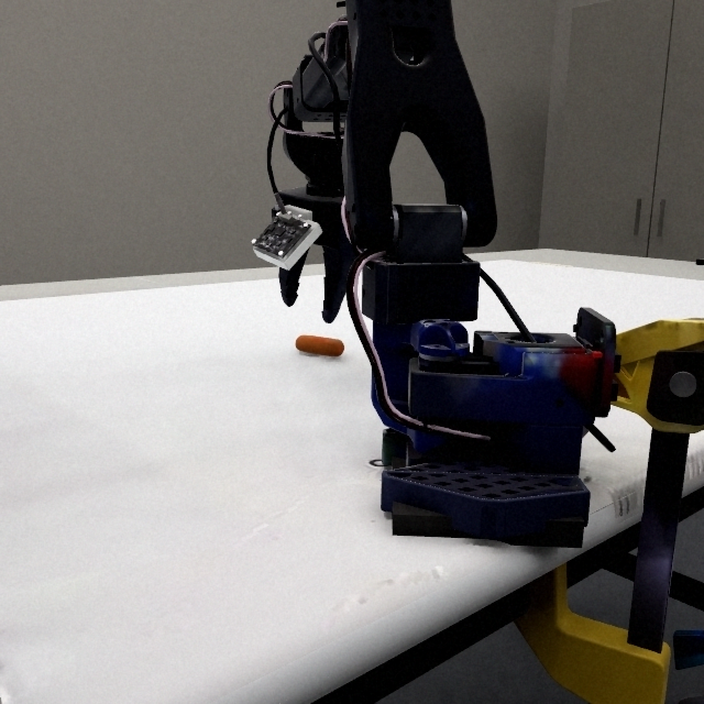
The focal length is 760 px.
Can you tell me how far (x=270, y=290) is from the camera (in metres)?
1.012

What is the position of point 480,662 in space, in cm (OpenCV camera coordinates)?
(29.6, 71.7, 174.9)

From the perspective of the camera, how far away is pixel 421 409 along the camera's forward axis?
335 mm

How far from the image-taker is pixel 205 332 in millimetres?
725

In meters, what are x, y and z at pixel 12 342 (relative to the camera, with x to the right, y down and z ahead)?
(-0.297, -0.008, 0.663)

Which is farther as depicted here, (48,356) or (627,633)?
(48,356)

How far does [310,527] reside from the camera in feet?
1.051

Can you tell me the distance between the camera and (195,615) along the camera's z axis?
25.4cm

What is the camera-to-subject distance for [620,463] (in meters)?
0.403

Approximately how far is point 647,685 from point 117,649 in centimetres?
28.0

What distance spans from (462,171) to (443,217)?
0.027 m

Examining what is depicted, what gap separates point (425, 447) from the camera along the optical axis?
1.134 feet

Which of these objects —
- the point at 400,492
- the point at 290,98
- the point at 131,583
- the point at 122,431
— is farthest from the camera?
the point at 290,98

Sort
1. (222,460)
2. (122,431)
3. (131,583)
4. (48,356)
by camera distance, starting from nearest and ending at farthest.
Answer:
(131,583)
(222,460)
(122,431)
(48,356)

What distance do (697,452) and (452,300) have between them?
0.598ft

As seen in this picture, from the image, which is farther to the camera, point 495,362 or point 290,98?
point 290,98

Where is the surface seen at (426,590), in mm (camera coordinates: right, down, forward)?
(27, 87, 278)

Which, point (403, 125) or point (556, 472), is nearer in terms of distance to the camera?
point (556, 472)

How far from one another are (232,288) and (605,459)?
699 millimetres

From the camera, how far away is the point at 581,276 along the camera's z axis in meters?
1.257

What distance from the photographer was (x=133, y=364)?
1.949ft

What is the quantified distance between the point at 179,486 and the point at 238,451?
5.4 centimetres

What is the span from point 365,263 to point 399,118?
71 mm
